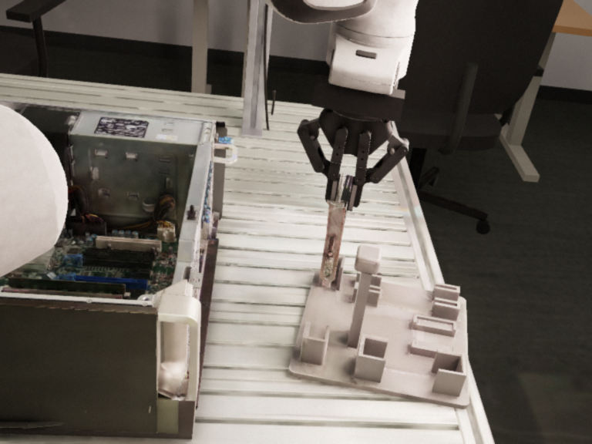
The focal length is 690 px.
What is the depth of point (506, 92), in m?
2.23
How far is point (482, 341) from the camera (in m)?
2.19
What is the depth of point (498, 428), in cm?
190.3
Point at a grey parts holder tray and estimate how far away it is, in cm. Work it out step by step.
Pixel: (398, 341)
Opposite edges: (305, 306), (467, 337)
Size in pixels = √((467 − 305)² + (337 − 306)²) = 165 px
Real size ≈ 22.0 cm
Distance from the camera = focal length × real size ÷ size in pixels = 690 × 22.0 ÷ 165 = 92.0 cm
